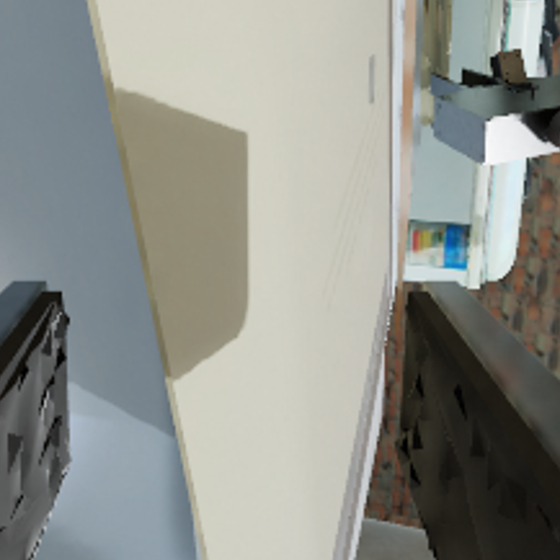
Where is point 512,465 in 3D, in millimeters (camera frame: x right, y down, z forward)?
(16, 12, 52)

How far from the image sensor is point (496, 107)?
60.6cm

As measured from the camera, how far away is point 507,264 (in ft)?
3.99

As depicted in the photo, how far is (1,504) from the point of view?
0.195ft

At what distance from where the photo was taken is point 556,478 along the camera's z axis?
4.9 cm

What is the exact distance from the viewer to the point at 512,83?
0.64 metres

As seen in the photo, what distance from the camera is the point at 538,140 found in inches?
23.99

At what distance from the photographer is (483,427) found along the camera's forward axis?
5.7 cm

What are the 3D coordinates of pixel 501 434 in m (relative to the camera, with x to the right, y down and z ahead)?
(0.016, 0.011, 0.054)

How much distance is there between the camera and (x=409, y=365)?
0.08m
